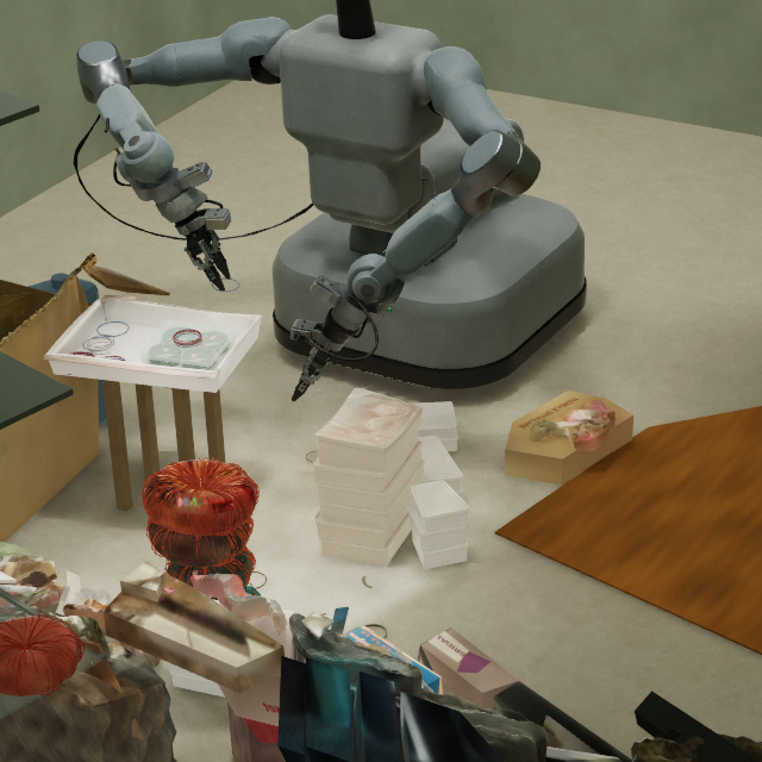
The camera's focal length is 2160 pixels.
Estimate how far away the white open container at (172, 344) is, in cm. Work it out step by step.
Physical size ≈ 35.2 cm
Opposite edges: (65, 332), (246, 353)
Apparent size = √((246 − 65)² + (353 − 332)²) = 182 px
Distance = focal length × physical size / apparent size = 2160 × 35.2 / 182 = 417.8 cm
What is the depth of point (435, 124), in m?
4.358
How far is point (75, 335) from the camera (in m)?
4.140
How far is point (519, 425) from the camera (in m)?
4.376
